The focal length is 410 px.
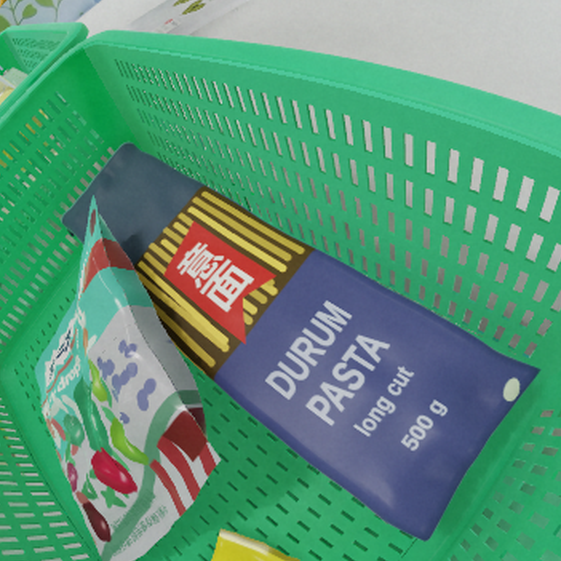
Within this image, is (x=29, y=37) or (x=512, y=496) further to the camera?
(x=29, y=37)

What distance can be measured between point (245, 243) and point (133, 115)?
0.141 metres

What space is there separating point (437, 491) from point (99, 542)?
0.161m

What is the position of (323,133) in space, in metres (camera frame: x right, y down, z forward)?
(0.015, -0.050, 0.134)

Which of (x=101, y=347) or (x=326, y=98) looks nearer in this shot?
(x=326, y=98)

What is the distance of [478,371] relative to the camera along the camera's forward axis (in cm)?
12.4

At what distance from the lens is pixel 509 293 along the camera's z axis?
12.8cm

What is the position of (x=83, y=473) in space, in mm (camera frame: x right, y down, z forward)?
(-94, 96, 170)

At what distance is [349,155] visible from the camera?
0.440ft

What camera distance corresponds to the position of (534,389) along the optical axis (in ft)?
0.477

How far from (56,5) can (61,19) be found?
0.102 feet

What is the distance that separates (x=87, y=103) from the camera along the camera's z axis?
0.767 ft

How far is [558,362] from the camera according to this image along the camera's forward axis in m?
0.129

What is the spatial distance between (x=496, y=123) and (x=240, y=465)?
6.60 inches

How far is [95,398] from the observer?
0.518ft

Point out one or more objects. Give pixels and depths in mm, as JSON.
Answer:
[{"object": "white sticker sheet", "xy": [189, 2], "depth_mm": 432}, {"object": "blue pasta packet", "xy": [282, 325], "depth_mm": 155}]

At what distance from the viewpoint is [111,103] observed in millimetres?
241

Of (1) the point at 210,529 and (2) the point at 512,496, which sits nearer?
(2) the point at 512,496
